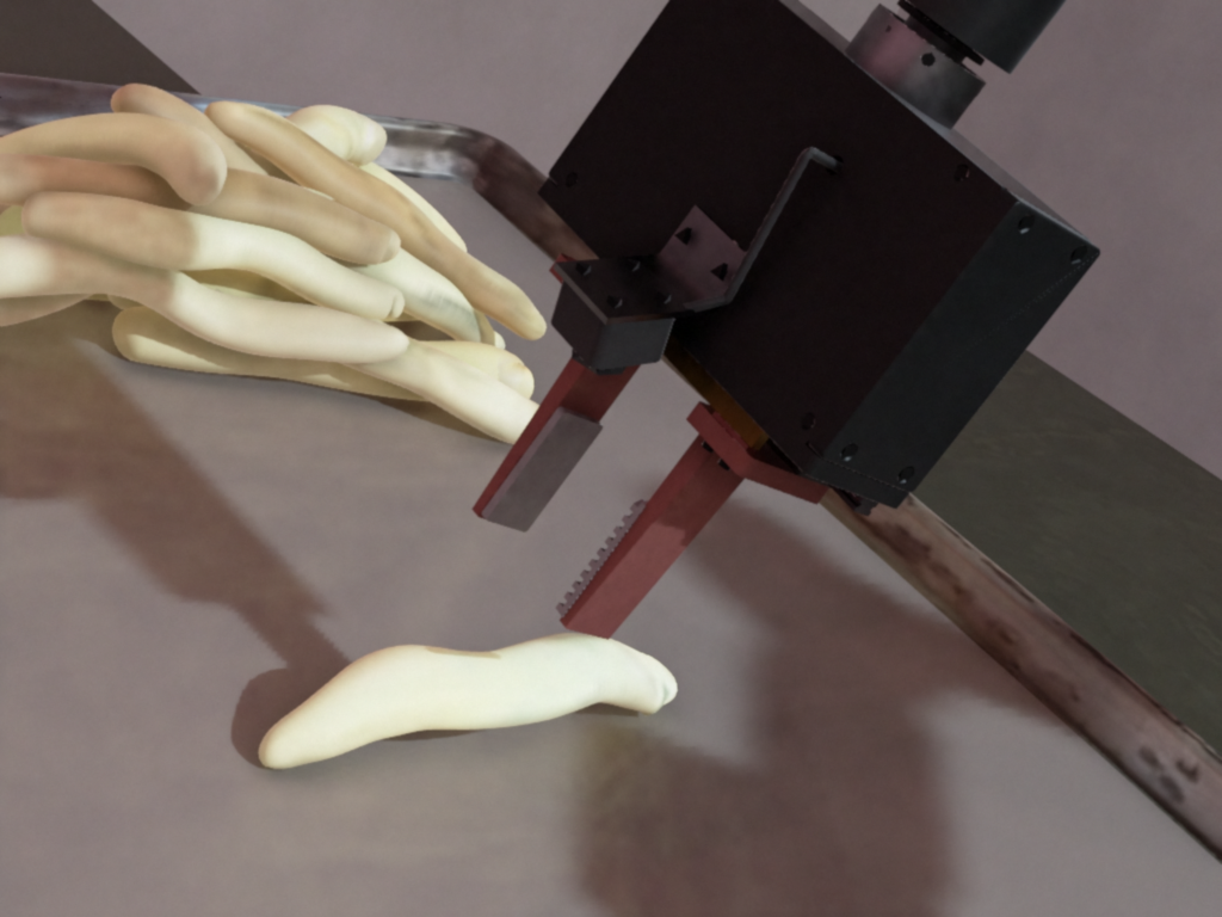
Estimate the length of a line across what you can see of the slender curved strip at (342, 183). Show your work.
Actual span ≈ 15.5 cm
Edge pixels: (224, 101), (545, 325)
Span in pixels = √((545 - 224)² + (325 - 101)²) = 391 px
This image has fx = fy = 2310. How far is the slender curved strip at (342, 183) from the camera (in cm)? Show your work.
Depth = focal length · actual span / span in pixels = 2310 · 15.5 / 391 = 91.6 cm
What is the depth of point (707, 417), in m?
0.62
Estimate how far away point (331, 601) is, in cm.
74.9
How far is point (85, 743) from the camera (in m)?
0.64
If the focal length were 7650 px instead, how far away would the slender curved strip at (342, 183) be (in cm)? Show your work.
Depth = focal length · actual span / span in pixels = 7650 · 15.5 / 391 = 303.3 cm
